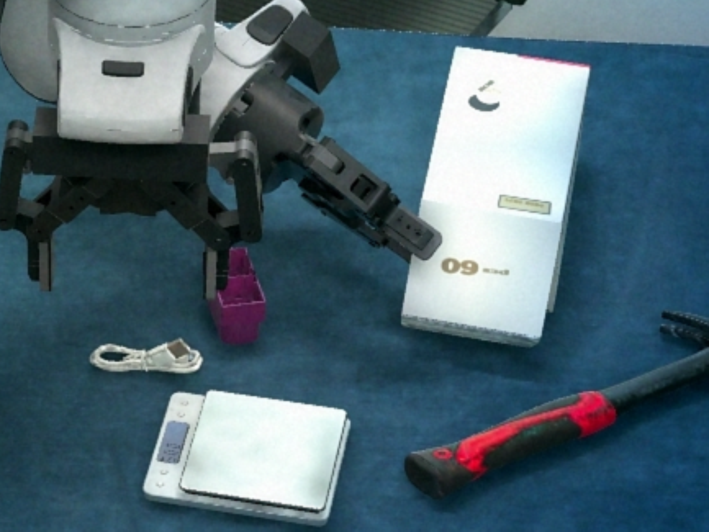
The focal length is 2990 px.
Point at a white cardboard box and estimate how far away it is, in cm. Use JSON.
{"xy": [496, 236], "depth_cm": 208.2}
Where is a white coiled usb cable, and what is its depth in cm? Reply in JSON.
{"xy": [180, 356], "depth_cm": 205.9}
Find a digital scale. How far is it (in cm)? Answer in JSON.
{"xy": [236, 475], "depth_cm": 196.8}
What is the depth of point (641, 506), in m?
1.977
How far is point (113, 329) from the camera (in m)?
2.107
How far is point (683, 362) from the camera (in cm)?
206.3
